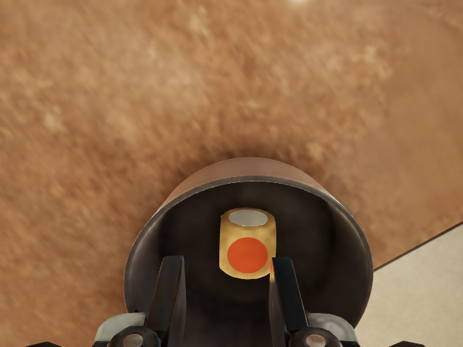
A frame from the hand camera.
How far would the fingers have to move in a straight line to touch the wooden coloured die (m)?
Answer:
0.022m.
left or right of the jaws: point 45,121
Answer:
Left.
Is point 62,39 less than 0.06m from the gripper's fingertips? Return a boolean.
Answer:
False
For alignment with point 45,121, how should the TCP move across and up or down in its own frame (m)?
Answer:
Left: 0.071m and up: 0.041m.
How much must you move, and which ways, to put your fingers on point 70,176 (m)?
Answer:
Left: 0.063m, up: 0.019m and forward: 0.047m.
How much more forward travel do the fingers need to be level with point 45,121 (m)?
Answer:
0.047m.
